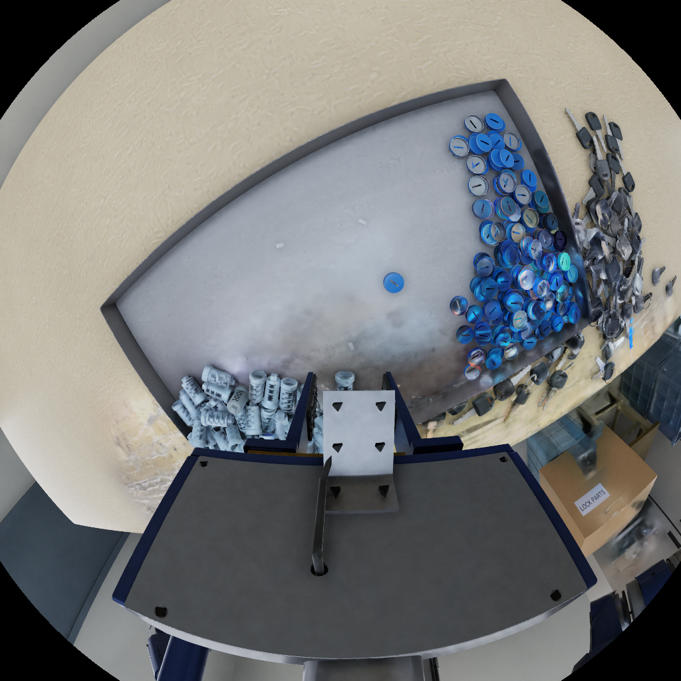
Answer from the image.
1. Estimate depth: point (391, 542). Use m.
Estimated at 0.073 m.
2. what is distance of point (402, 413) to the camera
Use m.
The camera is 0.159 m from point (402, 413).
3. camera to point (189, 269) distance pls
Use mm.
Roughly 228 mm.
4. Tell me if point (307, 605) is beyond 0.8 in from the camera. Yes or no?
Yes.
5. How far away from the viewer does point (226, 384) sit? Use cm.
Somewhere near 25.1 cm.
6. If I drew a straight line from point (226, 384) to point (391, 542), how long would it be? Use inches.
I'd say 8.6 in.
